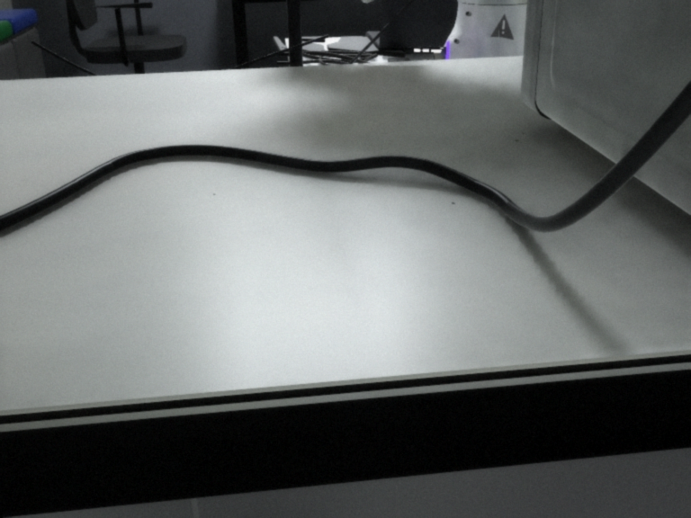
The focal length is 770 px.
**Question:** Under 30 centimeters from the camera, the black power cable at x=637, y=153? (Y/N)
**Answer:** Y

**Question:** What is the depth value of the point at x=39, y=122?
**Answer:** Estimated at 58.2 centimeters.

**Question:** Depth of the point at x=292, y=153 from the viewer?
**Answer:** Approximately 49.3 centimeters.

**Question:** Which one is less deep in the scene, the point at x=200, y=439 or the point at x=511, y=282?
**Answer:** I'd say the point at x=200, y=439.

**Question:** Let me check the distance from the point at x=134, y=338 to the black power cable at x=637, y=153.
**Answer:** Around 18.8 centimeters, point to point.

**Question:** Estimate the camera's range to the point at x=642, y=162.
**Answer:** It's 25.5 centimeters away.

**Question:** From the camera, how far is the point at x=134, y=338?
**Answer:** Looks like 28.2 centimeters.

